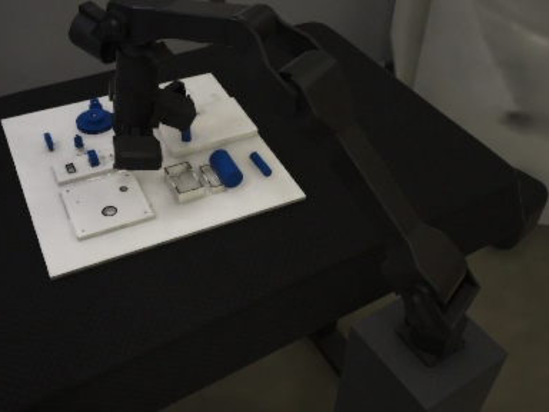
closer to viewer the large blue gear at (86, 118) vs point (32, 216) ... Point (32, 216)
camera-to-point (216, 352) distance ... 816 mm
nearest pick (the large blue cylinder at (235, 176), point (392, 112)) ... The large blue cylinder at (235, 176)
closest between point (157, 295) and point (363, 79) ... Point (157, 295)
